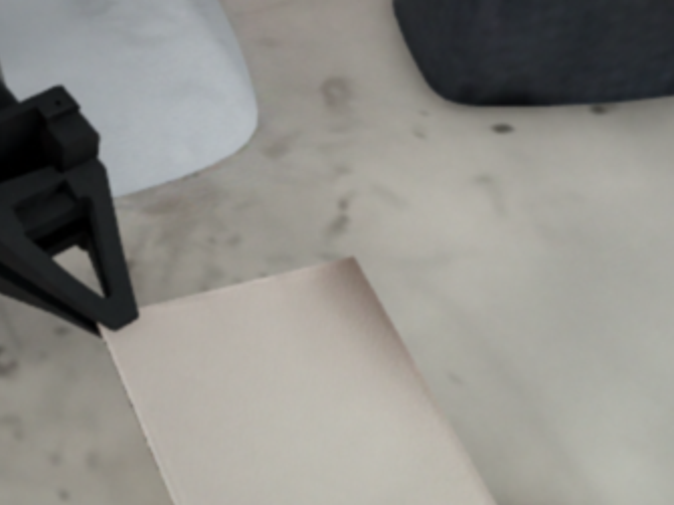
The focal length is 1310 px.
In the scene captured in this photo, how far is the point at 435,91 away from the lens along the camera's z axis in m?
0.834

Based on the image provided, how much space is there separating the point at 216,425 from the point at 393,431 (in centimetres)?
8.1

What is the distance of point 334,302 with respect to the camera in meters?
0.629

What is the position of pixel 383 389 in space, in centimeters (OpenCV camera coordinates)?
(2.2, 6.4, 60.9)

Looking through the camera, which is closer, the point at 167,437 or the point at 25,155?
the point at 167,437

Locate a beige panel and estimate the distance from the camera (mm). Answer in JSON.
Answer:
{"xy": [292, 461], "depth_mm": 581}

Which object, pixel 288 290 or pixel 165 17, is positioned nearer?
pixel 288 290

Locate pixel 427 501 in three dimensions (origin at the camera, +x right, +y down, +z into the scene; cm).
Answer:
(4.0, 11.1, 58.4)

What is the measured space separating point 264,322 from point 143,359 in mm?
60

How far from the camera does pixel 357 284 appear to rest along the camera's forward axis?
2.089 feet

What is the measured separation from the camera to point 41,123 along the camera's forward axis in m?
0.607

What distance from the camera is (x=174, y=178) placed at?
779 millimetres

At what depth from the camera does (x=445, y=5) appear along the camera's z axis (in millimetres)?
799

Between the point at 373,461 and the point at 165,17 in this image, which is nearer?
the point at 373,461

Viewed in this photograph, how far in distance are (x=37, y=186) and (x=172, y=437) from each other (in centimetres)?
13.2

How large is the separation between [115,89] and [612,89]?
31.3 cm

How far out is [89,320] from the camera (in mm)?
607

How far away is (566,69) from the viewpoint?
0.816 metres
